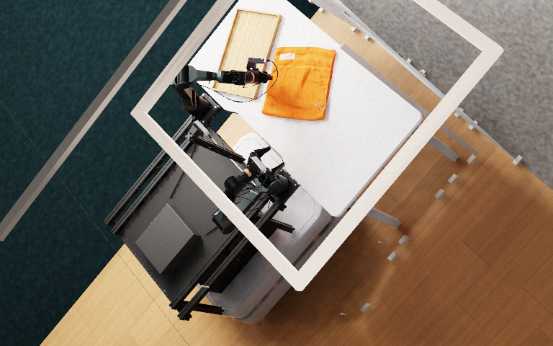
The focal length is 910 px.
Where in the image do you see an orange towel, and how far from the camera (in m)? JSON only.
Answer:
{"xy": [296, 74], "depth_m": 4.311}

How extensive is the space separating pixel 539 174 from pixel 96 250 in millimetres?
2718

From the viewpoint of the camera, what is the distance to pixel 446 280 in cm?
452.9

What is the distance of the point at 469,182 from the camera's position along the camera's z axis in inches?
180.43

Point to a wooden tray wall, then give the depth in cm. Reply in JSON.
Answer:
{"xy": [227, 41], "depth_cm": 452.9}

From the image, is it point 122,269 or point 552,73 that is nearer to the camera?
point 552,73

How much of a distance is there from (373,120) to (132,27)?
237.2cm

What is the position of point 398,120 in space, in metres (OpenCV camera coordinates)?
(0.538, -0.230, 4.014)

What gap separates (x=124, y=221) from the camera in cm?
457.7

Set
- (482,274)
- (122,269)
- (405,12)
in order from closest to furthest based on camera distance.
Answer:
(482,274), (405,12), (122,269)

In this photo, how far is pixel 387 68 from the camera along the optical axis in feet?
16.221

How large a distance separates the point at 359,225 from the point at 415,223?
309mm

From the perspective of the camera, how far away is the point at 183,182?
448.1 centimetres

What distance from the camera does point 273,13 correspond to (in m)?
4.431

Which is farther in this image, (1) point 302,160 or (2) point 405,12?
(2) point 405,12

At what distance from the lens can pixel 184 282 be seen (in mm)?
4350

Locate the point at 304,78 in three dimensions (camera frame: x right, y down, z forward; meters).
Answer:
(0.134, -0.445, 4.279)

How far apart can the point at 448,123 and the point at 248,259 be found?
1.248 m

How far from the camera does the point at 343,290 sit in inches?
188.30
